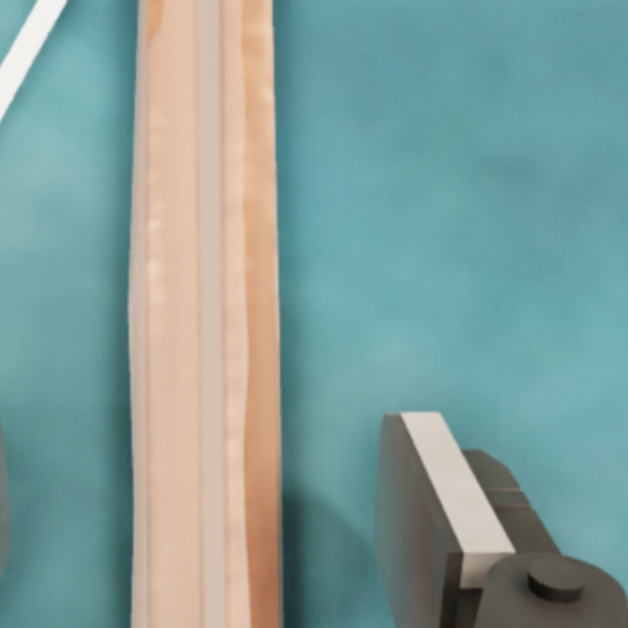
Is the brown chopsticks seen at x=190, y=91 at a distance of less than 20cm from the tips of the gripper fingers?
yes

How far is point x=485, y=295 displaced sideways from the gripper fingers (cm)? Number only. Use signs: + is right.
4.5

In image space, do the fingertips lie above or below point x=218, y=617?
above

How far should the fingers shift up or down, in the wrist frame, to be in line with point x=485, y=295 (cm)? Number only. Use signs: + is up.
1.6

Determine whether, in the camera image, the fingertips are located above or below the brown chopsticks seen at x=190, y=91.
below

